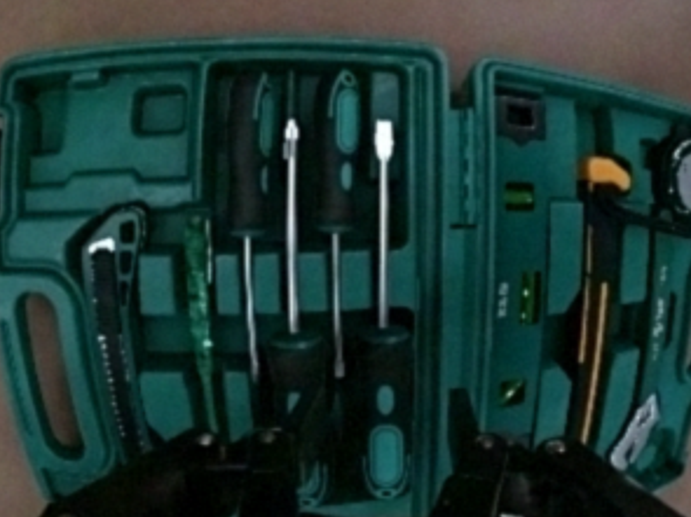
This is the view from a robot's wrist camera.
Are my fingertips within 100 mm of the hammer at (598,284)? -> no
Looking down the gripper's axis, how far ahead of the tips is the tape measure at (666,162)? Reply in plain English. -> Looks like 122 mm.
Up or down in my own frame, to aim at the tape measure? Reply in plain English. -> In the picture, up.
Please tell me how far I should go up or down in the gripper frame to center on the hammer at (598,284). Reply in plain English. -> The up/down move of the end effector in its own frame that lines it up with the hammer at (598,284) is 27 mm up.
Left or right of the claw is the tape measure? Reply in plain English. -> Pretty sure it's right.
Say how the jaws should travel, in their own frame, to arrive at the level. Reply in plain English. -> That's 68 mm right, 2 mm up and 82 mm forward.
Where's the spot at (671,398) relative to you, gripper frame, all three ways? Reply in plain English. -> To get to the spot at (671,398): 224 mm right, 82 mm down and 133 mm forward.
